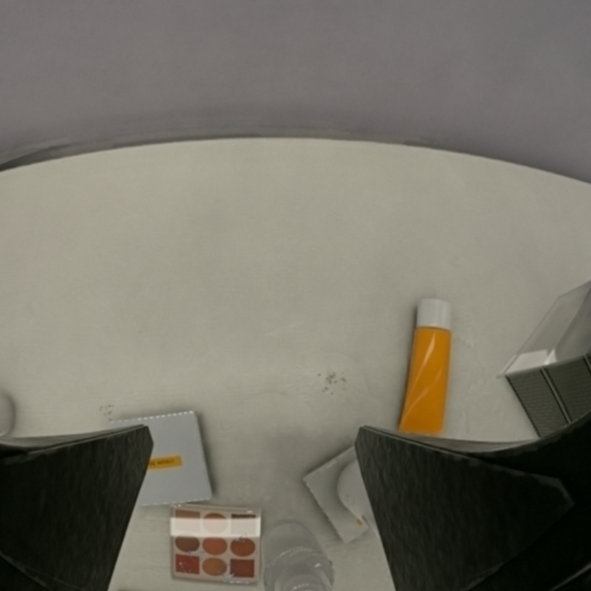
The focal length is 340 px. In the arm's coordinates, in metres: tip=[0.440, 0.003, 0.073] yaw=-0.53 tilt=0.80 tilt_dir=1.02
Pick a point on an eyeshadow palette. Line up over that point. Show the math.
Eyeshadow palette: at (211, 540)
Spot straight below the gripper: (251, 416)
Error right in the picture ≈ -0.031 m
Error up in the picture ≈ -0.103 m
Picture right, in the arm's axes = (cos(yaw), sin(yaw)) = (cos(-0.53), sin(-0.53)) = (0.863, -0.506)
Picture up, in the arm's axes = (-sin(yaw), cos(yaw)) = (0.506, 0.863)
Move = error right × picture right + error up × picture up = -0.031 × (0.863, -0.506) + (-0.103) × (0.506, 0.863) = (-0.079, -0.073) m
Goal = tip + move = (0.440, 0.003) + (-0.079, -0.073) = (0.361, -0.070) m
Distance to move = √((-0.079)² + (-0.073)²) = 0.108 m
Already lined up (within 0.02 m)? 0.108 ≥ 0.02, so no
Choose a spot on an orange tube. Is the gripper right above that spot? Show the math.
Orange tube: at (426, 419)
Spot straight below the gripper: (251, 416)
Error right in the picture ≈ 0.146 m
Error up in the picture ≈ -0.010 m
Picture right, in the arm's axes = (cos(yaw), sin(yaw)) = (cos(-0.53), sin(-0.53)) = (0.863, -0.506)
Picture up, in the arm's axes = (-sin(yaw), cos(yaw)) = (0.506, 0.863)
Move = error right × picture right + error up × picture up = 0.146 × (0.863, -0.506) + (-0.010) × (0.506, 0.863) = (0.121, -0.083) m
Goal = tip + move = (0.440, 0.003) + (0.121, -0.083) = (0.561, -0.080) m
Distance to move = √(0.121² + (-0.083)²) = 0.147 m
Lined up (within 0.02 m)? 0.147 ≥ 0.02, so no
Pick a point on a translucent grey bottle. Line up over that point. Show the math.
Translucent grey bottle: at (297, 545)
Spot straight below the gripper: (251, 416)
Error right in the picture ≈ 0.029 m
Error up in the picture ≈ -0.086 m
Picture right, in the arm's axes = (cos(yaw), sin(yaw)) = (cos(-0.53), sin(-0.53)) = (0.863, -0.506)
Picture up, in the arm's axes = (-sin(yaw), cos(yaw)) = (0.506, 0.863)
Move = error right × picture right + error up × picture up = 0.029 × (0.863, -0.506) + (-0.086) × (0.506, 0.863) = (-0.018, -0.089) m
Goal = tip + move = (0.440, 0.003) + (-0.018, -0.089) = (0.422, -0.086) m
Distance to move = √((-0.018)² + (-0.089)²) = 0.091 m
Already lined up (within 0.02 m)? 0.091 ≥ 0.02, so no
